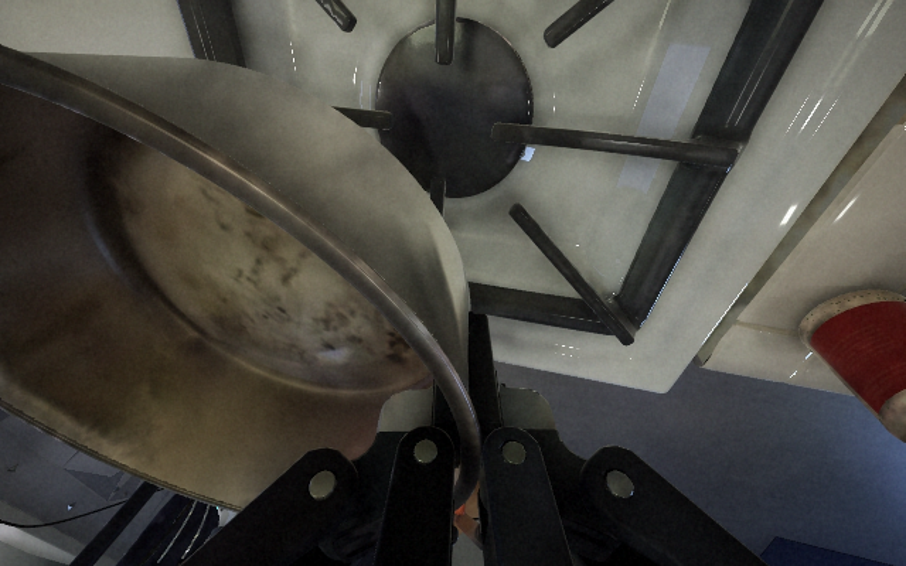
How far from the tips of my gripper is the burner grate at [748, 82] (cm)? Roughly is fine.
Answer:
Approximately 15 cm.
